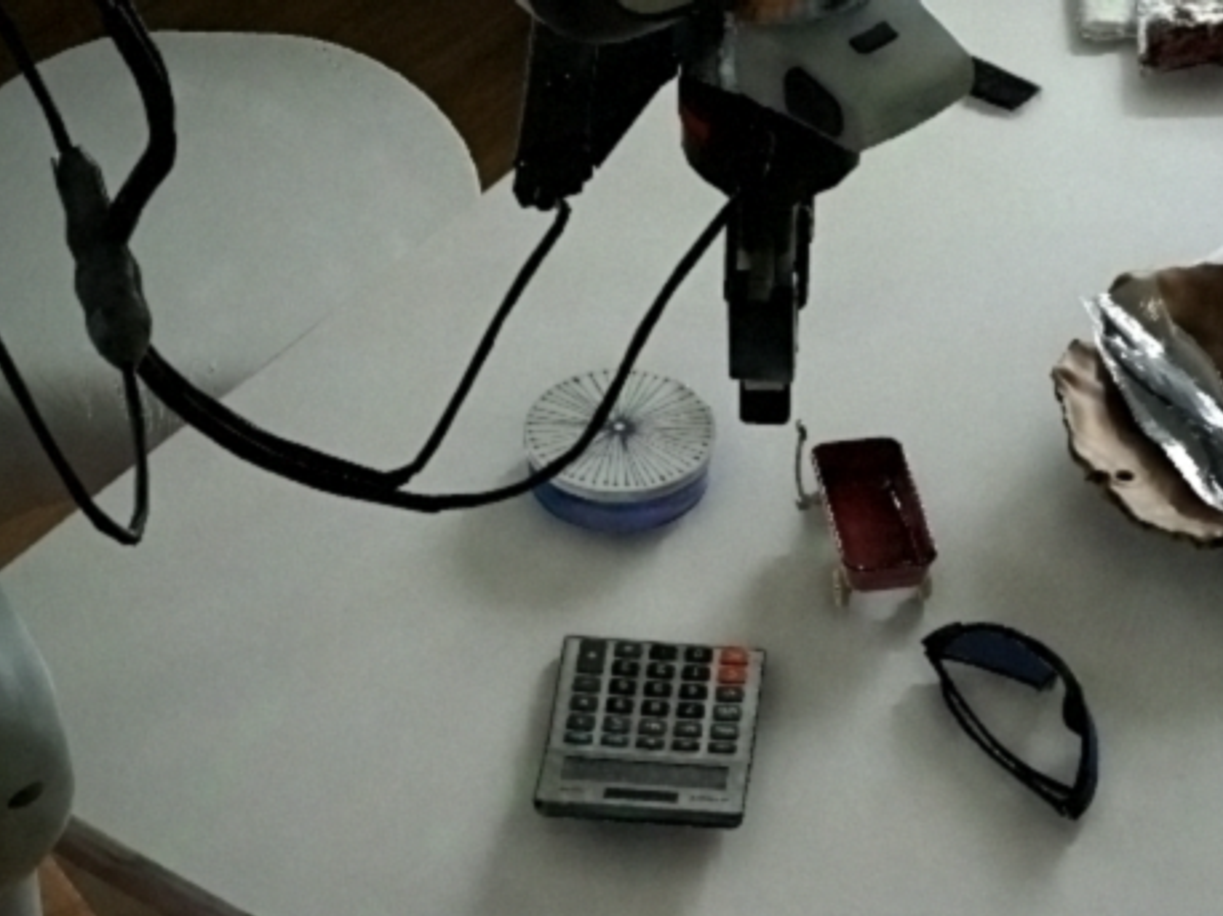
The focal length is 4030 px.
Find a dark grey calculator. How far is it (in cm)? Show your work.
Location: (604, 762)
Edges: (550, 725), (755, 739)
Size in pixels = sqrt((755 - 550)^2 + (739 - 725)^2) = 205 px
Real size: about 10.2 cm
Depth = focal length * real size / size in pixels = 4030 * 10.2 / 205 = 200.5 cm
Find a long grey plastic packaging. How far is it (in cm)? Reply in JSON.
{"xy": [1194, 407], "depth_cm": 213.8}
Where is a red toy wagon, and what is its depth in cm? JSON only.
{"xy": [887, 556], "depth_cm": 208.8}
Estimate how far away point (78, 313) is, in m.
2.55
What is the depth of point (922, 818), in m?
1.99
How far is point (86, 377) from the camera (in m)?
2.51
